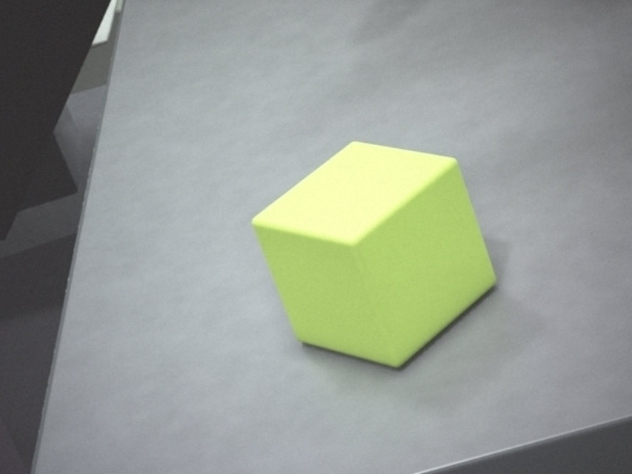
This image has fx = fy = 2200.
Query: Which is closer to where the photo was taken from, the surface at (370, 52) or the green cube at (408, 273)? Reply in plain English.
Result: Pretty sure it's the green cube at (408, 273).
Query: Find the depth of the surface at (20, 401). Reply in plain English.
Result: Its depth is about 101.2 centimeters.
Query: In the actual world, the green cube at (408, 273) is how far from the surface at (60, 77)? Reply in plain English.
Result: It comes to 32.3 centimeters.
